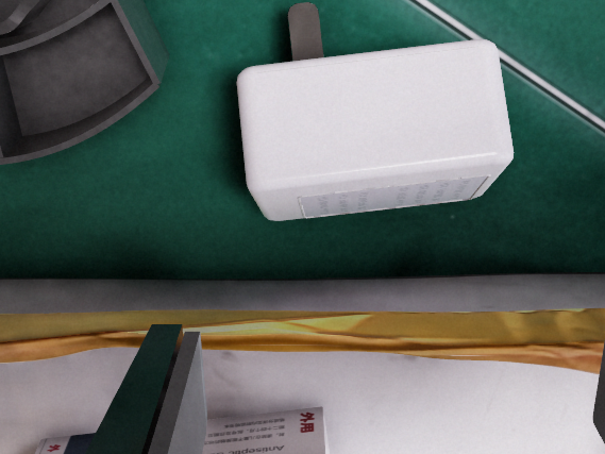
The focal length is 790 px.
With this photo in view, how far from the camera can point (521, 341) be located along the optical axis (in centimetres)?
14.9

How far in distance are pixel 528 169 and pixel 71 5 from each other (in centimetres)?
10.9

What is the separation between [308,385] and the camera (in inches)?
8.13

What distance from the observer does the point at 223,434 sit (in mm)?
203

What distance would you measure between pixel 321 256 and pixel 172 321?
0.050 m

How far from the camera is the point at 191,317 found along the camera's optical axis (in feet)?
0.530

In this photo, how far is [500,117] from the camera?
0.142 metres

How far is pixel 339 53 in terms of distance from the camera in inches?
6.96

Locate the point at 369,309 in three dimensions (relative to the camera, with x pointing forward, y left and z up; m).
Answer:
(0.170, -0.014, -0.018)

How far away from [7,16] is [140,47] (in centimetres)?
2.7

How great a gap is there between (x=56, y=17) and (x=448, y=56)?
0.255 ft

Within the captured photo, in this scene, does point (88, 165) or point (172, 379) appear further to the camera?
point (88, 165)

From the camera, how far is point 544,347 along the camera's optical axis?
0.481 feet

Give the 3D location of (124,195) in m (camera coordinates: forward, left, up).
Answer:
(0.189, 0.043, 0.008)

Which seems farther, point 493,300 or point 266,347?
point 493,300

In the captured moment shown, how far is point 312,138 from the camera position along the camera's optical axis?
0.468 ft

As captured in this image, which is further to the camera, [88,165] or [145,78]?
[88,165]
